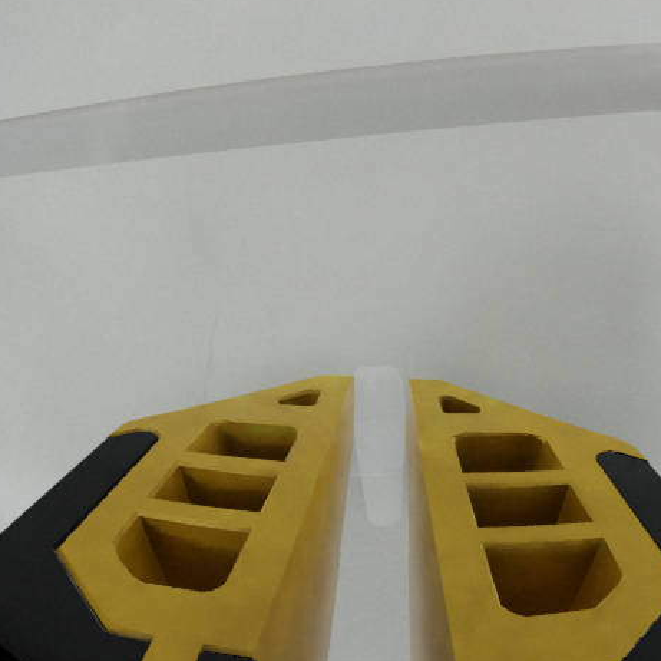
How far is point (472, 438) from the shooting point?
7.6 cm

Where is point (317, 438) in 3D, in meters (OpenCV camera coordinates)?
(-0.002, 0.013, 0.075)

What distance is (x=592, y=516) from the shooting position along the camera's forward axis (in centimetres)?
5.6

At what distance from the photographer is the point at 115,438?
0.072m

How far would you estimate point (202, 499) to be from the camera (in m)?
0.071

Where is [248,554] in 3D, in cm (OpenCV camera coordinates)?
(-0.7, 1.9, 5.3)

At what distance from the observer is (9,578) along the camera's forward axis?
0.148ft

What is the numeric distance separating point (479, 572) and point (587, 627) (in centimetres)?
1.0

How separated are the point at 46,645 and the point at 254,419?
1.73 inches

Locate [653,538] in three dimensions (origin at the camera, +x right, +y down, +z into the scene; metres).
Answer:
(0.028, 0.020, 0.051)

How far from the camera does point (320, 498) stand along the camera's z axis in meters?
0.069

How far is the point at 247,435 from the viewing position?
0.266ft

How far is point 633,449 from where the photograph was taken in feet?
0.224

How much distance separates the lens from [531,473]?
0.214 ft

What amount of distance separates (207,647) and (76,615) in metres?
0.010
